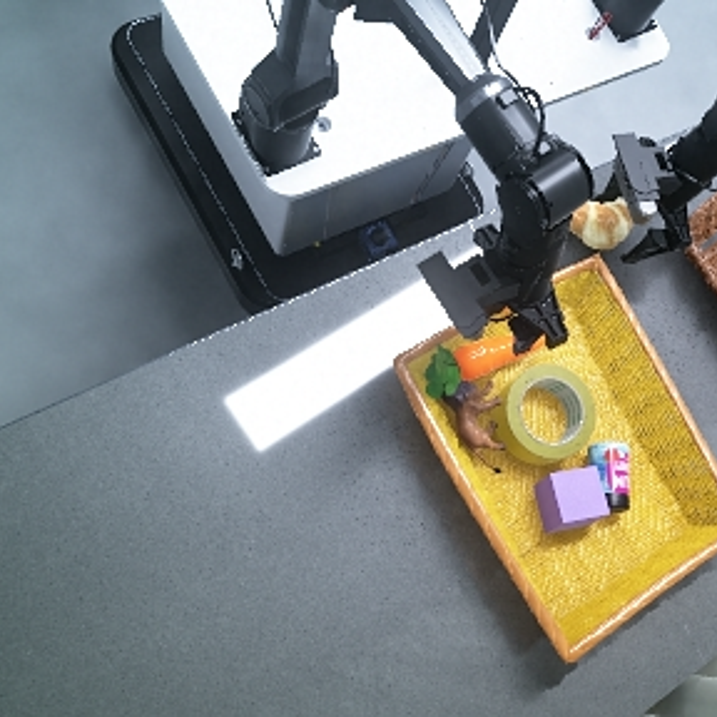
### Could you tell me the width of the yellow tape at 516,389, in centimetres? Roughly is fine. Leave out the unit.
11

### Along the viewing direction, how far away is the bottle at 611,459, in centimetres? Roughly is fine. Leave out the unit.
101

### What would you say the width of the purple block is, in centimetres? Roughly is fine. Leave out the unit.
8

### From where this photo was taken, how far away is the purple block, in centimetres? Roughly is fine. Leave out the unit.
97

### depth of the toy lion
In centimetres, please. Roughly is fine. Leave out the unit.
98

